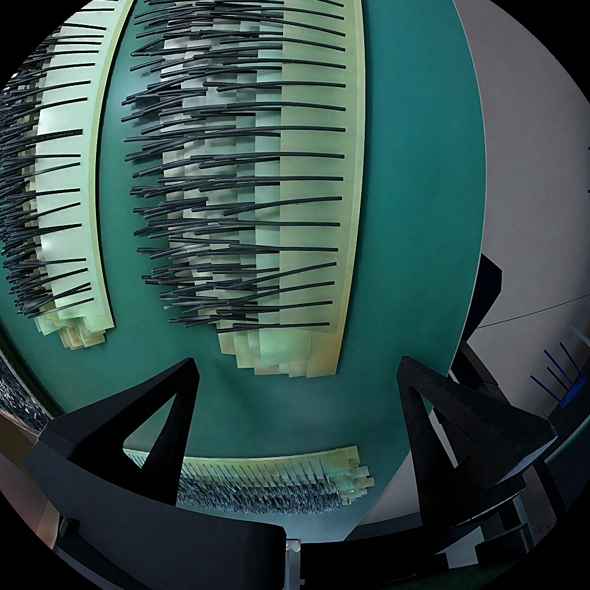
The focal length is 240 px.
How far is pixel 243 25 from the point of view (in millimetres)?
47

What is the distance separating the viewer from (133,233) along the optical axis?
0.094 m

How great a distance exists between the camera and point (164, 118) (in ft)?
0.223

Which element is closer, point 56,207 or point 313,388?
point 56,207

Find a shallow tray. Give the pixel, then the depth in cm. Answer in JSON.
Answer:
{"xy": [36, 392], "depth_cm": 15.7}

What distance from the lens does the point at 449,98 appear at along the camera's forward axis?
6.5cm

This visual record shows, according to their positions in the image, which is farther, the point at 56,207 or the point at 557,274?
the point at 557,274

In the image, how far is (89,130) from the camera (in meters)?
0.063

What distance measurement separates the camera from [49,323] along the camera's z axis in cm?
9.9

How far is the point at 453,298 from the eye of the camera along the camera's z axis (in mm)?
112

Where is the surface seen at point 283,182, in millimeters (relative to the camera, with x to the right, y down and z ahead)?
(-4, -38, 75)

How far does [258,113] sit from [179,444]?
0.133 m

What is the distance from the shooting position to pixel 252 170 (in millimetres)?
77

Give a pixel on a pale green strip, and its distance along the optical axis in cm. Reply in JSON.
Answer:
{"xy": [326, 244], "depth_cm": 9.0}

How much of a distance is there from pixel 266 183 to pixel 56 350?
0.221 metres

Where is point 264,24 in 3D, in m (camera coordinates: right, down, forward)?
(-0.010, -0.095, 0.046)

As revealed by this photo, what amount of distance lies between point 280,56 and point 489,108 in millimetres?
1170

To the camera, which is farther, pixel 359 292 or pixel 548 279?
pixel 548 279

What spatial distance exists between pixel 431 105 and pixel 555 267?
1777 millimetres
